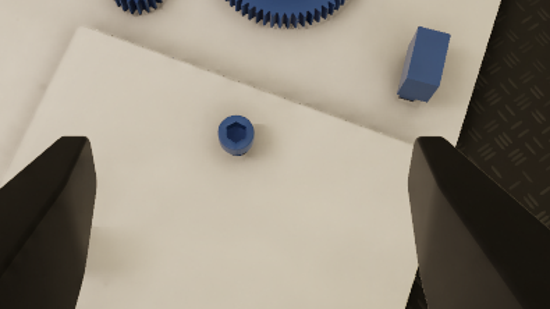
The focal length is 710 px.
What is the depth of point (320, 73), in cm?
28.1
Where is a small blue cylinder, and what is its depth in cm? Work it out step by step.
Location: (234, 130)
Edge pixels: (236, 115), (236, 155)
Apparent size = 155 - 115 = 40 px
True size ≈ 1.4 cm
Distance = focal length * true size / apparent size = 710 * 1.4 / 40 = 24.8 cm
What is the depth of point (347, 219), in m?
0.250
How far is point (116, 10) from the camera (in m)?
0.288
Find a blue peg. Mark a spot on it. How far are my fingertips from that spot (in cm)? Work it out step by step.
Where the fingertips would meet: pixel (252, 162), depth ≈ 11.2 cm
Blue peg: pixel (417, 67), depth ≈ 25.3 cm
Forward = object depth - fingertip depth = 25.3 - 11.2 = 14.1 cm
Right of the fingertips ≈ 5.8 cm
Down from the fingertips ≈ -2.6 cm
Straight-line distance = sqrt(forward^2 + right^2 + down^2) = sqrt(14.1^2 + 5.8^2 + (-2.6)^2) = 15.5 cm
